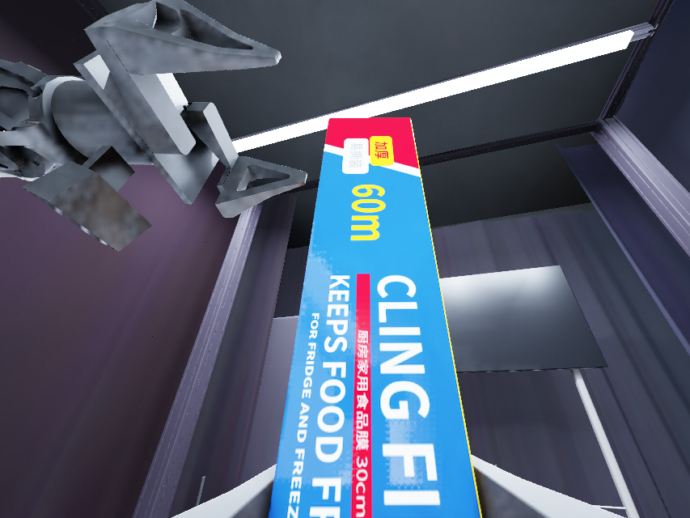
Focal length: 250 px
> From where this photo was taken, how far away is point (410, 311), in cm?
about 8.4 cm
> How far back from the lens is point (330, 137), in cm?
about 14.2 cm
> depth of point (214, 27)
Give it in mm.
about 166 mm
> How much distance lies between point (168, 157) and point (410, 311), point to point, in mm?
about 221 mm
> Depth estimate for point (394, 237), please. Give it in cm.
about 10.1 cm
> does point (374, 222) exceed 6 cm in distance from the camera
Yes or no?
yes
